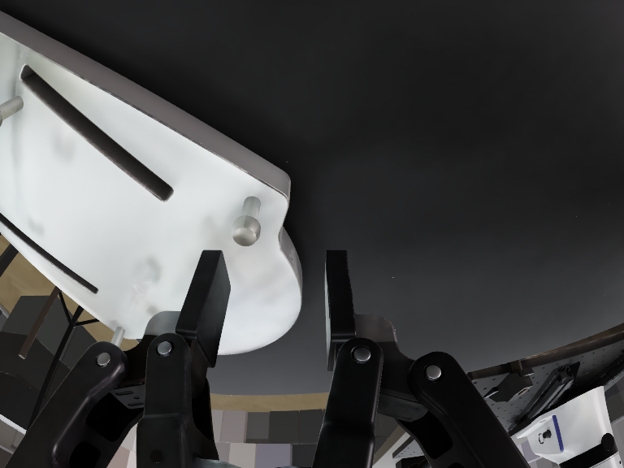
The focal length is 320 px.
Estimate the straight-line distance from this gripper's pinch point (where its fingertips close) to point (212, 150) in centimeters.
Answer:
5.5

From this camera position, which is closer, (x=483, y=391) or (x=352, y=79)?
(x=352, y=79)

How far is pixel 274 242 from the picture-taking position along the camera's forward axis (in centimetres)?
15.5

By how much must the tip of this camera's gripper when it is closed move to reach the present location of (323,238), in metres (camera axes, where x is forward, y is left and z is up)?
(0.062, -0.020, 0.010)

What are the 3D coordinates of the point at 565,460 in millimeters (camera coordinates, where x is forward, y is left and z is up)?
(337, -453, -404)

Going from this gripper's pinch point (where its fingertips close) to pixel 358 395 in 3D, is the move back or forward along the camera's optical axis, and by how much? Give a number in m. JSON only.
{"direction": "back", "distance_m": 0.053}

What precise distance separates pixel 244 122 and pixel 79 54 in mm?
91

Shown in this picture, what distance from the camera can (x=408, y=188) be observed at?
0.529 feet

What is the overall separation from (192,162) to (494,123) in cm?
14.5

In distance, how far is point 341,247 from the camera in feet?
0.610

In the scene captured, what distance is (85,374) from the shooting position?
0.065m

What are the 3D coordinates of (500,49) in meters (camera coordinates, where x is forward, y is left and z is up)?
(0.112, -0.087, 0.085)

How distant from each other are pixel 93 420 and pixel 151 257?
104 millimetres

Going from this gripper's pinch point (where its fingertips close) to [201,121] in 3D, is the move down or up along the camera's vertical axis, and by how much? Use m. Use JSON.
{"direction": "up", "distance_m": 0.064}

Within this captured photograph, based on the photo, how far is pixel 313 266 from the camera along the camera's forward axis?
19.5 cm

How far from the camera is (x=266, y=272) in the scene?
16.8 cm

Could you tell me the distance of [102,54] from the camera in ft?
0.360

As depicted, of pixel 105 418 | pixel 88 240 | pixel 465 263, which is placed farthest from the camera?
pixel 465 263

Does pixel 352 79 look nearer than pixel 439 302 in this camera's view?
Yes

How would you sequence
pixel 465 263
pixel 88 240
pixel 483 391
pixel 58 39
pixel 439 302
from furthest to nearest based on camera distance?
1. pixel 483 391
2. pixel 439 302
3. pixel 465 263
4. pixel 88 240
5. pixel 58 39

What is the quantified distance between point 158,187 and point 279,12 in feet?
0.315

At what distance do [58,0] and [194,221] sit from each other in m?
0.135

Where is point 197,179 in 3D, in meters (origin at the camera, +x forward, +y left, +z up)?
(0.132, 0.050, 0.024)

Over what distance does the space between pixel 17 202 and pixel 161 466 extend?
0.595 feet

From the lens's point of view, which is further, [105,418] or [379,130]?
[379,130]

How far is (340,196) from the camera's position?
0.164m

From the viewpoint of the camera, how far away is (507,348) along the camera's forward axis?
0.283m
